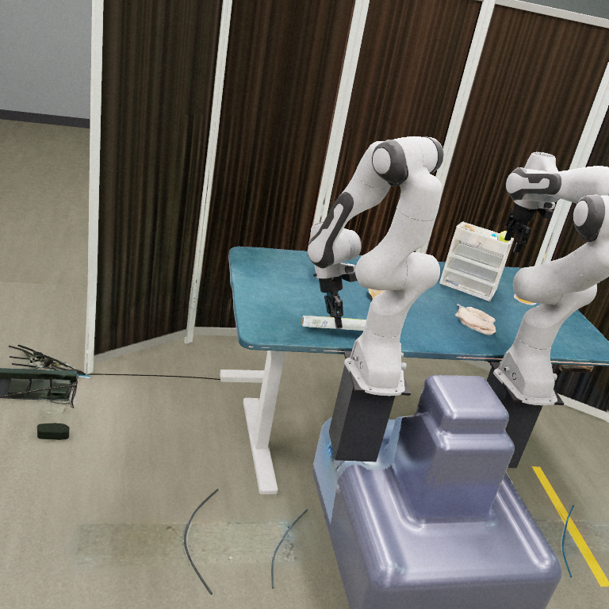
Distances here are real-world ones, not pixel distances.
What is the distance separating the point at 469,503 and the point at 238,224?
1.66 metres

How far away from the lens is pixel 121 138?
265.9cm

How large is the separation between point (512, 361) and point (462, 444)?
0.37m

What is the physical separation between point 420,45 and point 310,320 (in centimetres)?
142.4

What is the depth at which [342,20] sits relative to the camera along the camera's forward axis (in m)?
2.80

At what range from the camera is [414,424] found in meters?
2.14

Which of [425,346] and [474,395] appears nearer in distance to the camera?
[474,395]

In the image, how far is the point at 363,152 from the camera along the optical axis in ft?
10.26

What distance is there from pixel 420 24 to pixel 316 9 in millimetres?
456

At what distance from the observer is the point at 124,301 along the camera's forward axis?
3044 millimetres

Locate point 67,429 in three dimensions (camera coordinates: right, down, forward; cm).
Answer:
(-92.3, 48.5, 269.5)

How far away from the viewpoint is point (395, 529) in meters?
2.07

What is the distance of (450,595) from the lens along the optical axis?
6.493 ft

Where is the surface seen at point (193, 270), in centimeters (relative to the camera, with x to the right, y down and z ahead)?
(-51.8, -15.7, 322.2)

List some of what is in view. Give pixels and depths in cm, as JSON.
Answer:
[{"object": "pale pink towel", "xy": [465, 314], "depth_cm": 249.8}, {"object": "white drawer organizer", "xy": [477, 258], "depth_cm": 265.9}, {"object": "dark rounded block", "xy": [63, 430], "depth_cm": 268.5}]

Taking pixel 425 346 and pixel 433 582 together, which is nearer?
pixel 433 582

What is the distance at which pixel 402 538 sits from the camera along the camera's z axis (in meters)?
2.04

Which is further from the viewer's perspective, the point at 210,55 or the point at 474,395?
the point at 210,55
